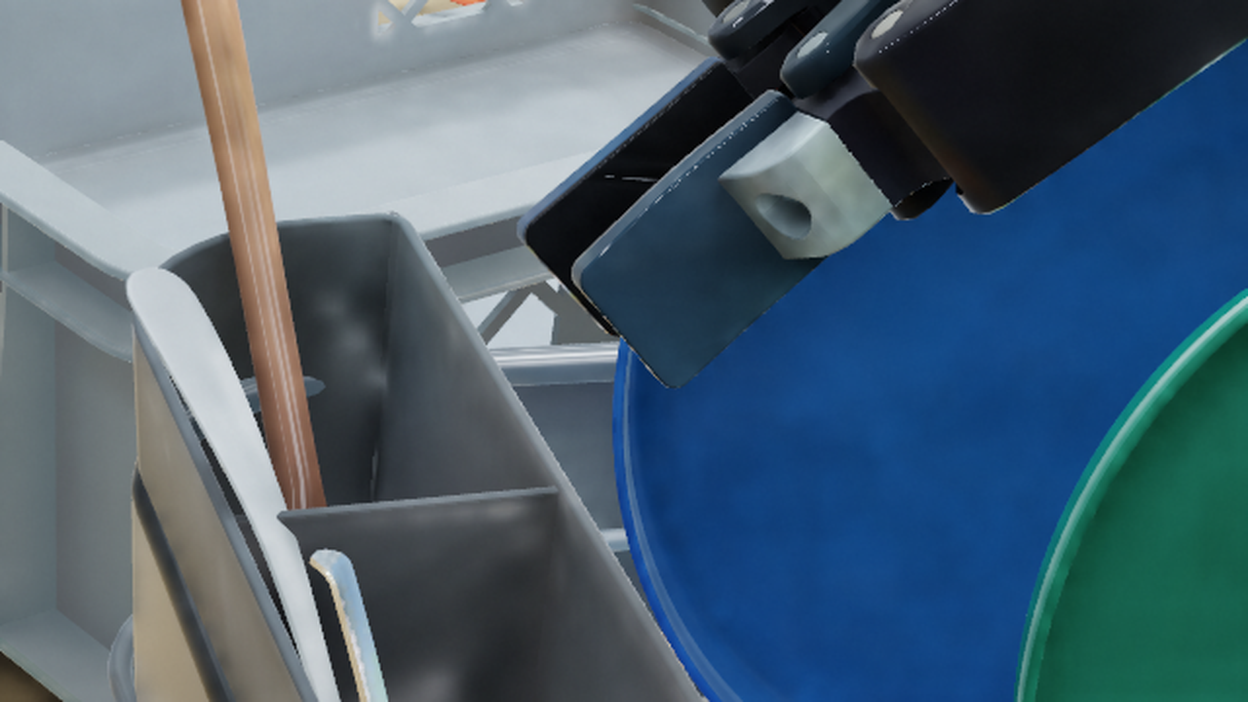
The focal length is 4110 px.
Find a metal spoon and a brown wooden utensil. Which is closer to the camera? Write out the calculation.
Metal spoon: pixel (162, 312), depth: about 68.1 cm
Brown wooden utensil: pixel (225, 32), depth: about 77.5 cm
Depths: 68.1 < 77.5
Closer to the camera: metal spoon
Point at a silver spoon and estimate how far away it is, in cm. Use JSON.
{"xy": [346, 584], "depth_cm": 58.9}
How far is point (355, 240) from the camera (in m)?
0.781
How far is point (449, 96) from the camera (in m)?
1.224
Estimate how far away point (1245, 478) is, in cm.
71.0
